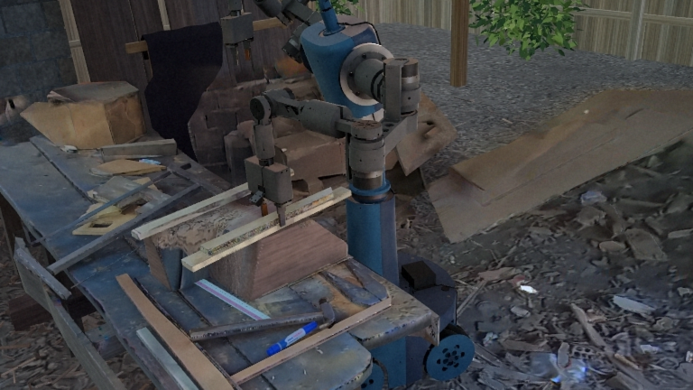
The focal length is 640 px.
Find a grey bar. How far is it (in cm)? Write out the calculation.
Position in the image: (69, 259)
Edge pixels: (39, 276), (209, 182)
Apparent size = sqrt((209 - 39)^2 + (276 - 182)^2) = 194 px
True size ≈ 58.2 cm
Depth = focal length * true size / apparent size = 640 * 58.2 / 194 = 192.0 cm
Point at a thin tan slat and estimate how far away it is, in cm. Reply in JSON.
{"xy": [358, 317], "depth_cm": 152.8}
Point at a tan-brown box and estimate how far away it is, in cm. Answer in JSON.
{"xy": [74, 106], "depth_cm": 263.4}
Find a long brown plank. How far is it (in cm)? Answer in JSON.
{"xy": [188, 353], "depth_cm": 142.7}
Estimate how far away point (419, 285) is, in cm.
222.7
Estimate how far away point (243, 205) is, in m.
1.79
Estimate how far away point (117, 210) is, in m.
2.06
